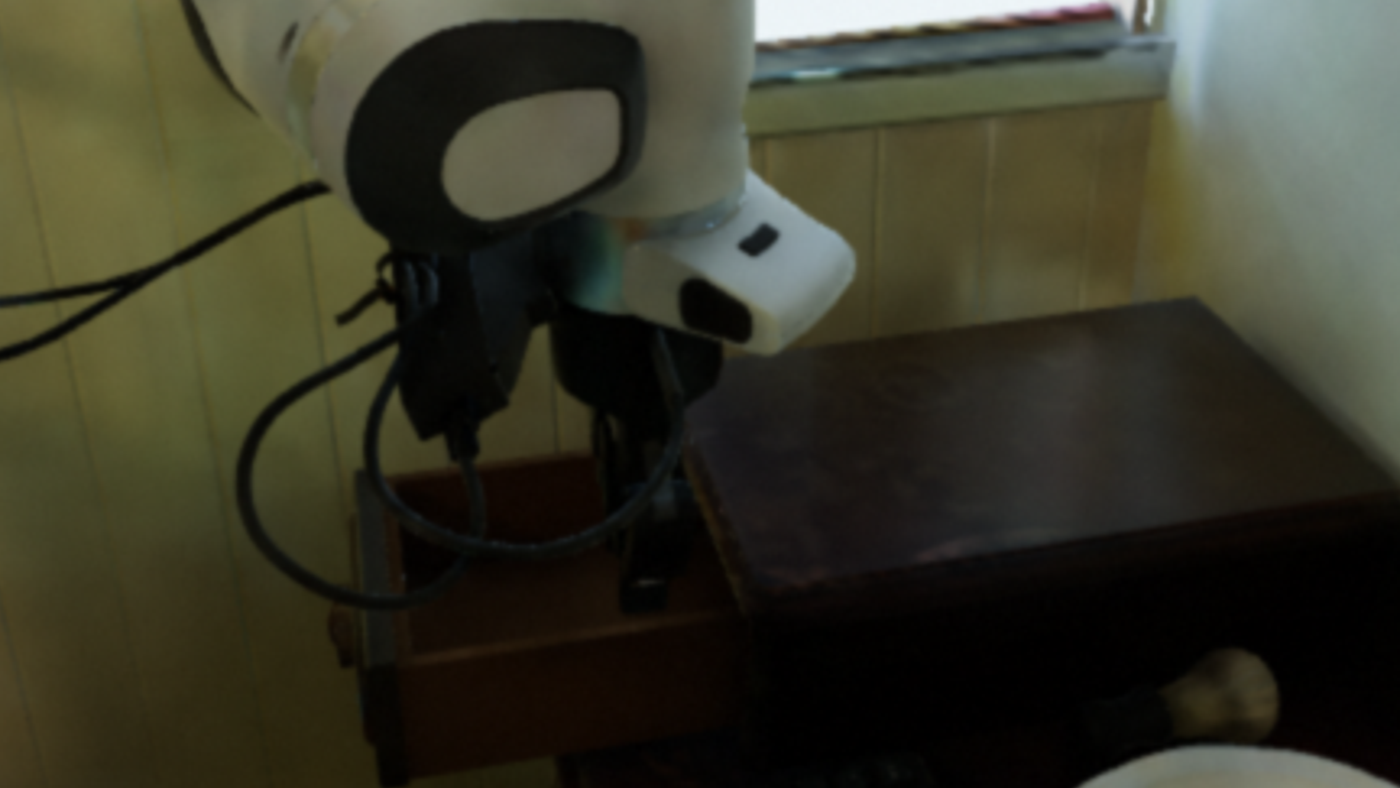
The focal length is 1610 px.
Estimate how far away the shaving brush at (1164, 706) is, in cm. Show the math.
Physical span ≈ 11.0 cm
Edge pixels: (1066, 722), (1276, 690)
Span in pixels = sqrt((1276 - 1066)^2 + (722 - 690)^2) = 212 px
Distance from the camera = focal length * physical span / span in pixels = 1610 * 11.0 / 212 = 83.5 cm
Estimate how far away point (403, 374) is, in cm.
60.9
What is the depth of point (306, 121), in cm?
54.7
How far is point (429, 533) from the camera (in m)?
0.53
